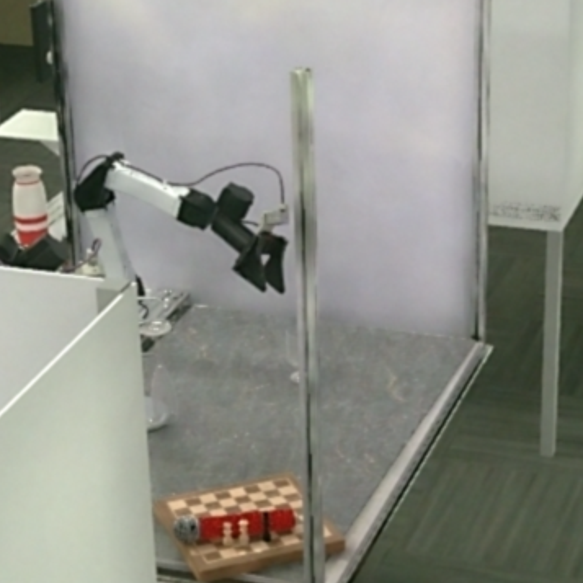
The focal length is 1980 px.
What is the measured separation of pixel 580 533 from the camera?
522.9 centimetres

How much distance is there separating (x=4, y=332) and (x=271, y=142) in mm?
2018

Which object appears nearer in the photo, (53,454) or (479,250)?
(53,454)

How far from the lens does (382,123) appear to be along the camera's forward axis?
450.2 cm

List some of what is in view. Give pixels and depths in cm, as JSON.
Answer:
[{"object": "white container", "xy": [25, 213], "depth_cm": 508.0}, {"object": "red microphone", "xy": [213, 528], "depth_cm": 370.4}, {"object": "clear wine glass", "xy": [165, 410], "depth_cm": 413.7}]

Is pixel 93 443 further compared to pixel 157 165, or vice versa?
pixel 157 165

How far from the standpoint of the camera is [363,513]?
3860 millimetres

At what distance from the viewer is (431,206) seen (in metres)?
4.540

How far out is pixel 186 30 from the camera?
4.585m

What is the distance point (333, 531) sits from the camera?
3.743 m

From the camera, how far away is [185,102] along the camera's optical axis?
4659mm

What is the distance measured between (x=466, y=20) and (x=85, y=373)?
6.904 feet

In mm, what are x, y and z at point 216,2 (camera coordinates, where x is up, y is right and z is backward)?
(655, -171, -4531)

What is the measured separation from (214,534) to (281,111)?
123.6cm

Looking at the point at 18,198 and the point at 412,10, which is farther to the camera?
the point at 18,198

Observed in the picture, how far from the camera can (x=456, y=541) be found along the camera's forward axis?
17.083 ft

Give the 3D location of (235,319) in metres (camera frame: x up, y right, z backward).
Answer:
(-0.066, -0.132, -4.702)

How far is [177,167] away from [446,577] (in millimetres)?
1262
